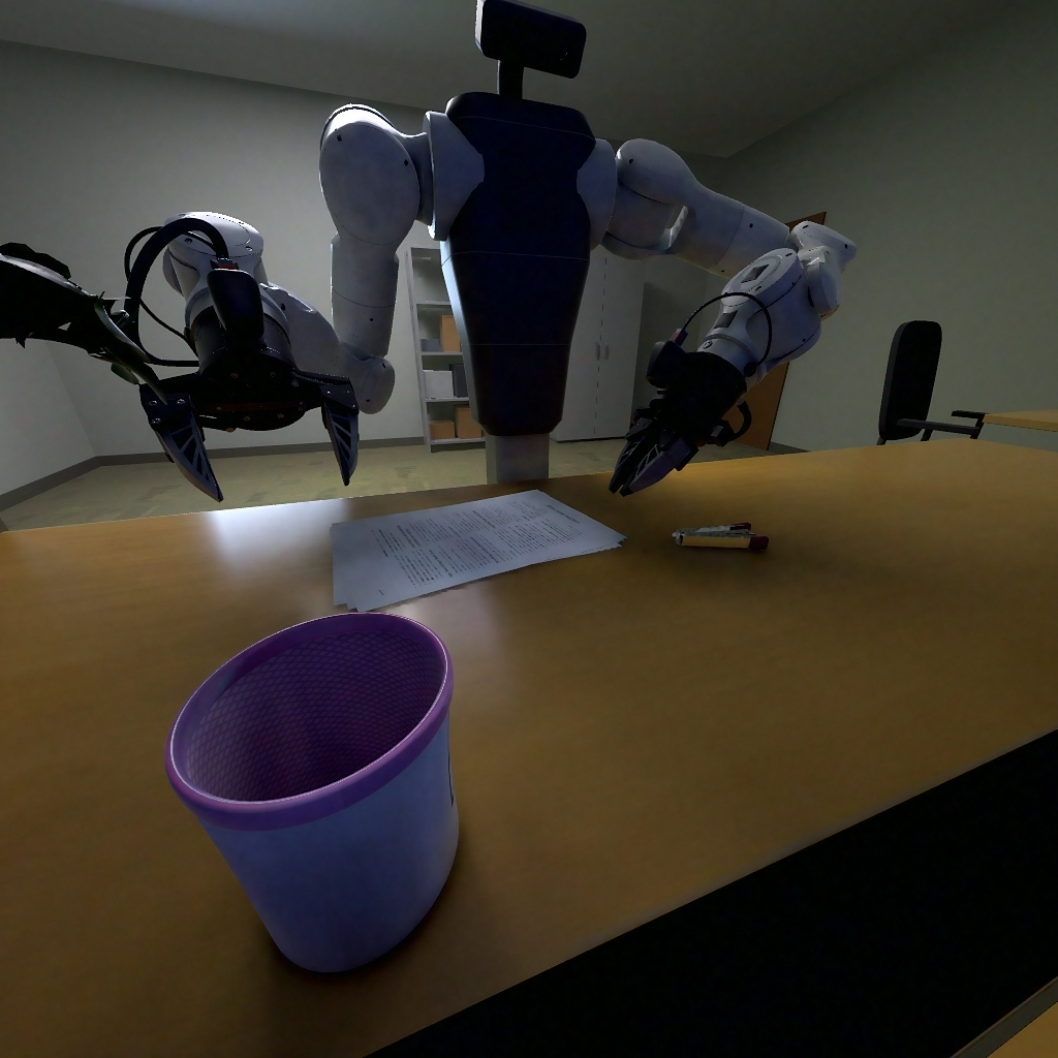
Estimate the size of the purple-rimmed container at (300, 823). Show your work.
Actual span ≈ 12.4 cm
Edges: (257, 641), (434, 904)
Span in pixels = √((434 − 257)² + (904 − 641)²) = 317 px
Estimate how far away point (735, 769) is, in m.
0.218
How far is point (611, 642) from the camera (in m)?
0.311
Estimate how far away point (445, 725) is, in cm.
14.7
